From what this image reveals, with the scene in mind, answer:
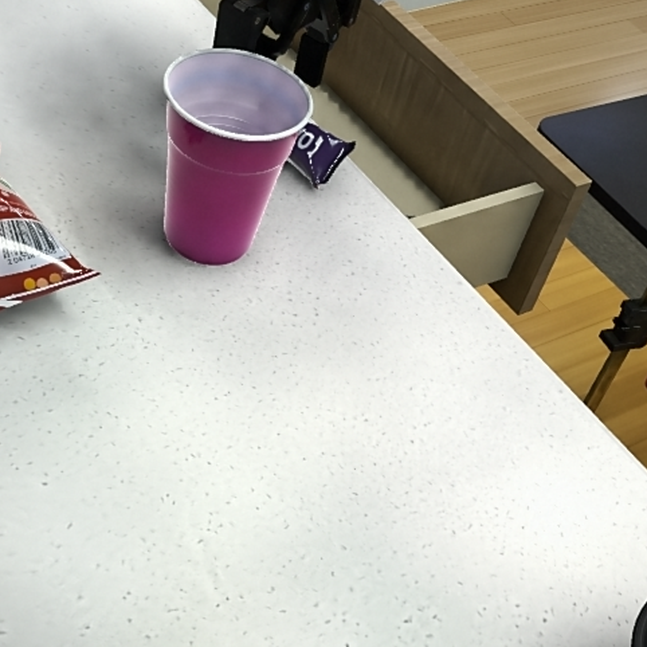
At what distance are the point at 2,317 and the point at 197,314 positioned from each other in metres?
0.119

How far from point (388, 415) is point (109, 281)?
0.636 ft

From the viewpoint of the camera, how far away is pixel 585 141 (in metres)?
1.192

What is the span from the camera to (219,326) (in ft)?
2.672

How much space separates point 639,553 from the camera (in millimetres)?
761

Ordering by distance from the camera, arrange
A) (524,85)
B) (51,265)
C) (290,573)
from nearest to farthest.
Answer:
(290,573) < (51,265) < (524,85)

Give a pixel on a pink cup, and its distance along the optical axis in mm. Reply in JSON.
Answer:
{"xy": [250, 109], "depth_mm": 842}

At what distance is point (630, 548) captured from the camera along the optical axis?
76.2 cm

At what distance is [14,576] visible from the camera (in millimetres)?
657

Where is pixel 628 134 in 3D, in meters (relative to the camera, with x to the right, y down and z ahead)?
(0.283, -0.175, 1.217)

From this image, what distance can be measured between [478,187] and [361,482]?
499 millimetres

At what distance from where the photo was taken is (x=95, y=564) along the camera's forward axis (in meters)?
0.673

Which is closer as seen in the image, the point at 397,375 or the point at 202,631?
the point at 202,631

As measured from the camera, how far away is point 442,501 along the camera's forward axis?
2.477 ft

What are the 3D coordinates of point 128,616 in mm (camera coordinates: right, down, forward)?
(-97, 146, 655)

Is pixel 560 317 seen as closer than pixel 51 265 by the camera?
No

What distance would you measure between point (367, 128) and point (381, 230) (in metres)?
0.395

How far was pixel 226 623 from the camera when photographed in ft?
2.184
